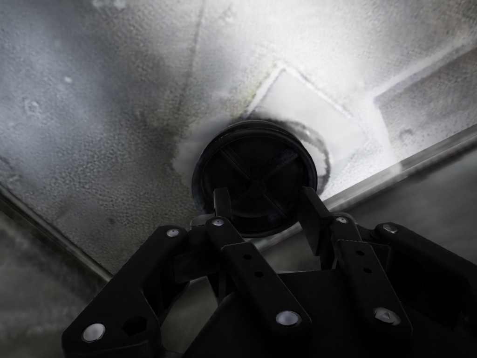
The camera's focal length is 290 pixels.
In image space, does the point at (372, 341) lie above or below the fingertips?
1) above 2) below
2)
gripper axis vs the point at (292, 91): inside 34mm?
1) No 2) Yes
1)
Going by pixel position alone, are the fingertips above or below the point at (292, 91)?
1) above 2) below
2)
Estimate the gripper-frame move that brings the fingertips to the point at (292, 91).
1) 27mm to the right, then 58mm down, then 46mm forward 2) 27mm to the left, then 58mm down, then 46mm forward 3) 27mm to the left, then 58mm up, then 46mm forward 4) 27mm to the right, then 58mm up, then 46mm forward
4)
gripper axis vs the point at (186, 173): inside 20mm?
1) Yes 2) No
2)
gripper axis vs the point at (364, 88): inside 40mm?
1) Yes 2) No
2)
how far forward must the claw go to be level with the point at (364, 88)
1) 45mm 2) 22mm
1)
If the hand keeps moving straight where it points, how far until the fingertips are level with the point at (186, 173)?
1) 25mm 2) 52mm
2)
